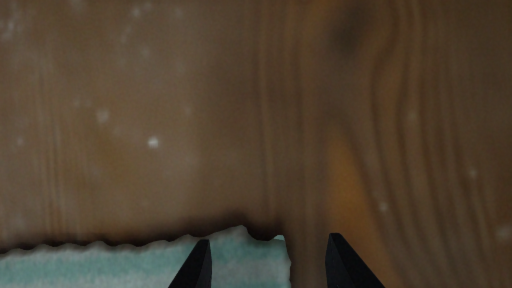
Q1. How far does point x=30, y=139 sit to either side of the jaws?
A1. Left 10.6 cm.

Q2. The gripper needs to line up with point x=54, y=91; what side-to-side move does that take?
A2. Left 9.4 cm.

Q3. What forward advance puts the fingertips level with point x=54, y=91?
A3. 7.0 cm.

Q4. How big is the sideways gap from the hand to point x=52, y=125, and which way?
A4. Left 9.5 cm.

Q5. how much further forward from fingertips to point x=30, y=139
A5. 5.9 cm.

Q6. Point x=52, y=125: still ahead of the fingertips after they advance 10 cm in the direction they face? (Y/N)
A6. N.

